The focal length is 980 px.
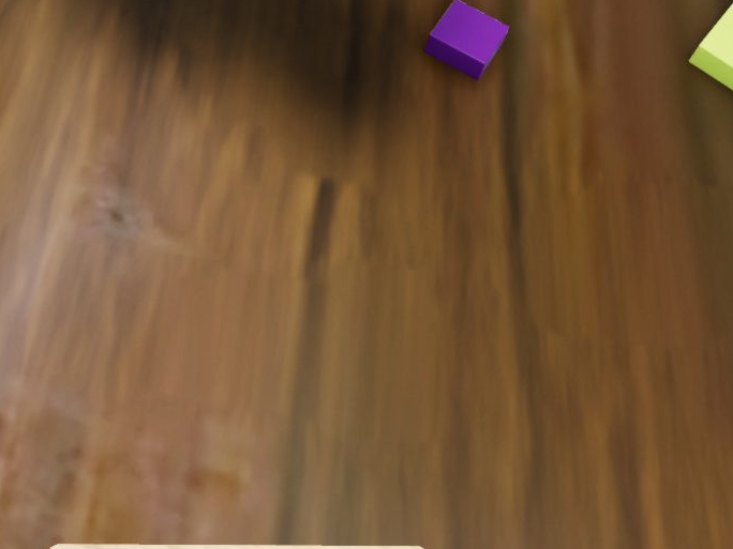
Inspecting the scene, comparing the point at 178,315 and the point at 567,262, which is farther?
the point at 567,262

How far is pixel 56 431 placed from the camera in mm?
318

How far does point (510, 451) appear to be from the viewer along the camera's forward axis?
1.133 feet

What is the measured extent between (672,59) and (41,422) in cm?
32.4

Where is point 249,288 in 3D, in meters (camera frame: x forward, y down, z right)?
(0.359, 0.005, -0.043)

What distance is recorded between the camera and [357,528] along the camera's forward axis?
320 millimetres

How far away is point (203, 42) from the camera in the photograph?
0.41 metres

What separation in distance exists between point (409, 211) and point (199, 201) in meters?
0.08

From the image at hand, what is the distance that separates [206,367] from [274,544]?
6.6 centimetres

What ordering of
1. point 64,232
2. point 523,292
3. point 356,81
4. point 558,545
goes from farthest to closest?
point 356,81 → point 523,292 → point 64,232 → point 558,545

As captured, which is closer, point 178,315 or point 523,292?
point 178,315

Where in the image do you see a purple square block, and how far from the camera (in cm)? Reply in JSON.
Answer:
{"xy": [468, 47], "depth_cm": 42.6}

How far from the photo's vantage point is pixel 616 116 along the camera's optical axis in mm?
438

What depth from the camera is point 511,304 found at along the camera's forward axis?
14.85 inches

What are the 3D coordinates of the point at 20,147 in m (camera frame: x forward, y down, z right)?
(0.371, -0.048, -0.131)

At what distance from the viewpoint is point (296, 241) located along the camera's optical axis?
0.37 meters

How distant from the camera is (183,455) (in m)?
0.32

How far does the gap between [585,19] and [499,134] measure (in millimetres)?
88
